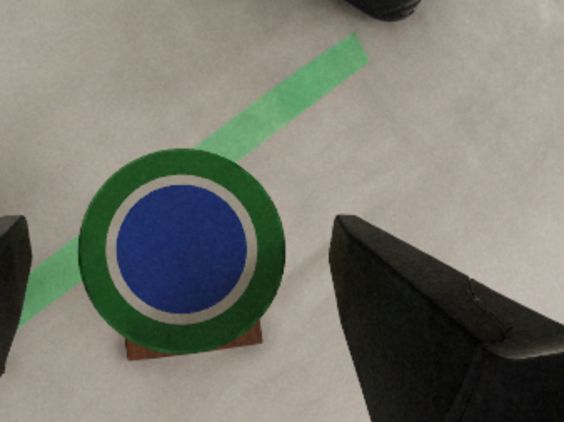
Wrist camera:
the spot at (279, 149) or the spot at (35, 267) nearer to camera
I'd say the spot at (35, 267).
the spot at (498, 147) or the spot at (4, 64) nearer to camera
I'd say the spot at (4, 64).
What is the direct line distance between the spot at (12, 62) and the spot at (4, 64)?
roughly 0.005m
